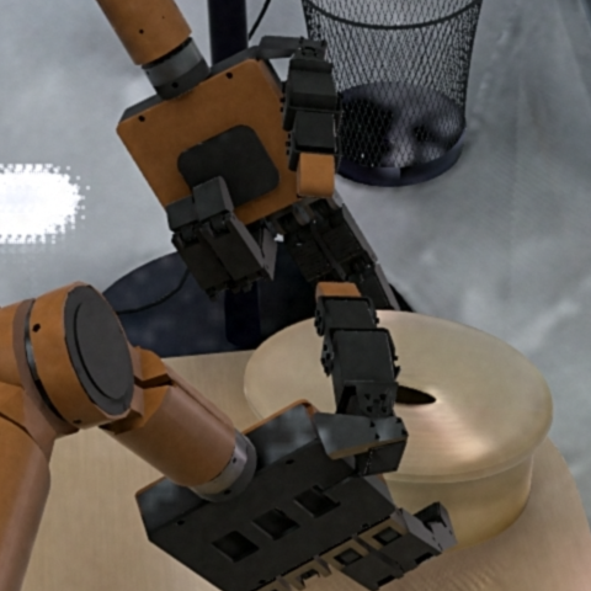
1. What's the depth to the black mesh waste bin at 377,148 in m? Just the number.
2.67
2. the depth at the spot at pixel 214,175 in m? Just the number.
1.51
3. Depth check: is the spot at pixel 259,486 in front of the spot at pixel 305,203 from the camera's point of view? (yes/no)
Yes
